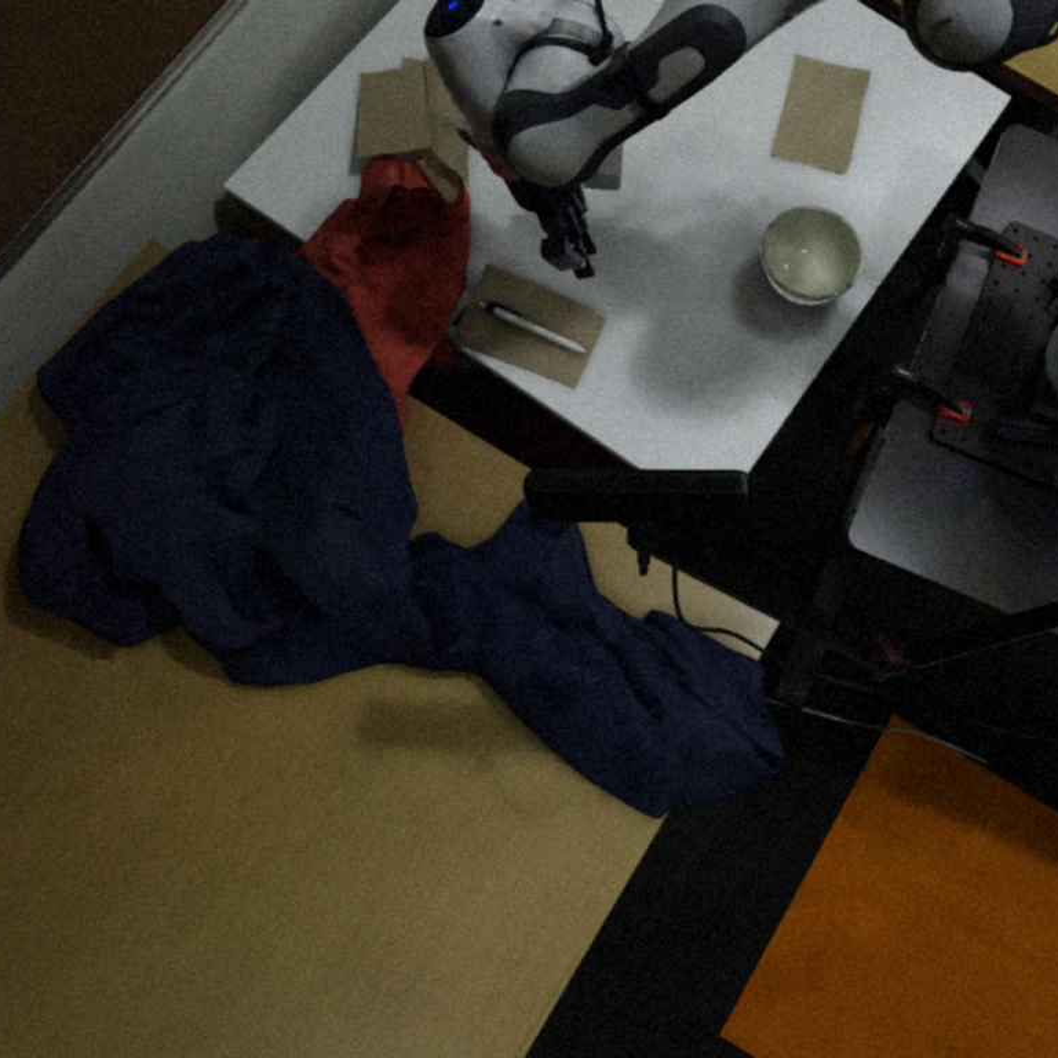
Q1. Guess how far the brown paper at (834, 108) is from the lens. Reply in plain English.
A1. Looking through the camera, the brown paper at (834, 108) is about 1.54m away.

Q2. Determine whether the brown paper at (834, 108) is narrower than 0.062m. Return a boolean.
A2. false

Q3. Does a 0.2m opening suffice to grasp the cream bowl at (825, 252) across its width? Return a boolean.
A3. true

Q4. Based on this photo, what's the distance between the brown paper at (834, 108) and the dark blue cloth at (250, 415)? Reply in plain English.
A4. Taking depth into account, the brown paper at (834, 108) and the dark blue cloth at (250, 415) are 0.87m apart.

